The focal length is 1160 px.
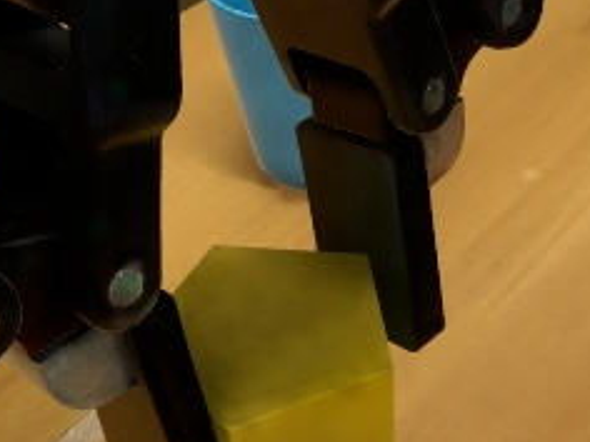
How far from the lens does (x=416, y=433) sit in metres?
0.358

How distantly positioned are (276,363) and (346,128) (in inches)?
1.45

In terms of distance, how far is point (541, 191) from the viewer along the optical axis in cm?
44.3

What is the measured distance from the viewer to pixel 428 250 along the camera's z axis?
0.180 meters

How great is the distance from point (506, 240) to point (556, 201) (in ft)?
0.098

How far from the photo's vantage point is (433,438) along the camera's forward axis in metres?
0.356

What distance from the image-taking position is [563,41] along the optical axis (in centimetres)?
52.5

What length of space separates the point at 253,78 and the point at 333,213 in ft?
0.798

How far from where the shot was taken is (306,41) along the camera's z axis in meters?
0.168

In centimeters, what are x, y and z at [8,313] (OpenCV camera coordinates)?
(-3.2, 1.0, 12.9)

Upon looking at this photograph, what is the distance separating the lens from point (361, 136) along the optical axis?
0.175 m

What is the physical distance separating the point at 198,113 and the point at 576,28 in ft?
0.584

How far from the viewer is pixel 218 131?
49.8 centimetres

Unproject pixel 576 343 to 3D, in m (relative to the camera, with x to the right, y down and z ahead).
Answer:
(0.092, 0.040, 0.380)

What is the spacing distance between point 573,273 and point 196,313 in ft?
0.837

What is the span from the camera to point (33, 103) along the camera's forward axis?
0.436 feet

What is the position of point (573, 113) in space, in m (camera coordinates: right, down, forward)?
(0.115, -0.045, 0.481)

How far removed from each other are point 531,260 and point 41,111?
30.4 centimetres
